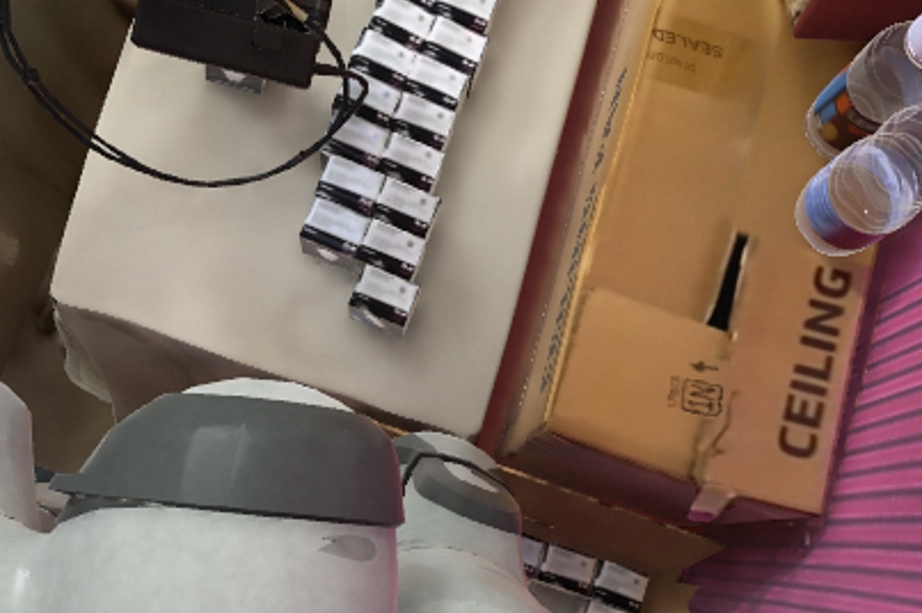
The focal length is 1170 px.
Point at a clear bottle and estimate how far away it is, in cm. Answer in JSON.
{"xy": [886, 170], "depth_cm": 65.1}
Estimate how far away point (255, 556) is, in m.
0.359
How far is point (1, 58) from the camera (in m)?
1.429
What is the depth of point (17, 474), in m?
0.610
